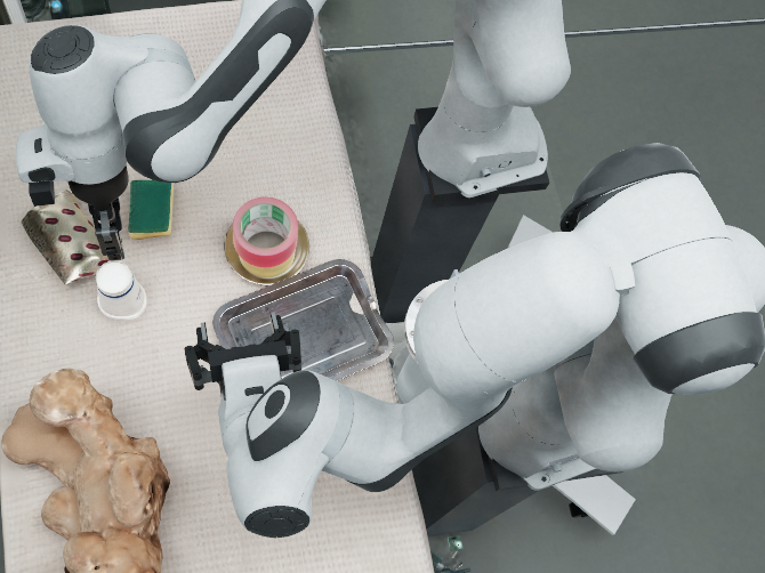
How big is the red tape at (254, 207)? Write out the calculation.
Physical size ~ 11.0 cm
Opposite edges: (265, 196), (265, 266)
Size in pixels = 266 - 196 = 70 px
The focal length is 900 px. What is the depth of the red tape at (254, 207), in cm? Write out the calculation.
Distance from the camera = focal length * physical size / size in pixels = 900 * 11.0 / 70 = 141.4 cm
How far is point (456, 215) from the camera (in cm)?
163.4
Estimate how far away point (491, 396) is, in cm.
80.5
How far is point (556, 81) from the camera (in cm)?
118.3
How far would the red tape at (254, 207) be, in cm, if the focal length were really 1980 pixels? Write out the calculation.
Distance from the camera = focal length * physical size / size in pixels = 1980 * 11.0 / 70 = 311.1 cm
